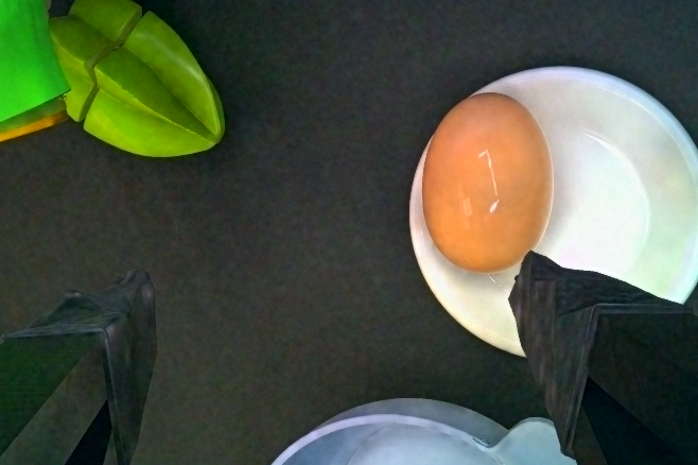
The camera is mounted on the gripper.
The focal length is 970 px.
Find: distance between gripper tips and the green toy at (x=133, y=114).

Close to 0.228 m.

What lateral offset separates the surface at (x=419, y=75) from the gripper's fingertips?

About 0.046 m right, I think.

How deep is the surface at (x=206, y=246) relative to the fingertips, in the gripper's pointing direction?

Estimated 0.207 m.

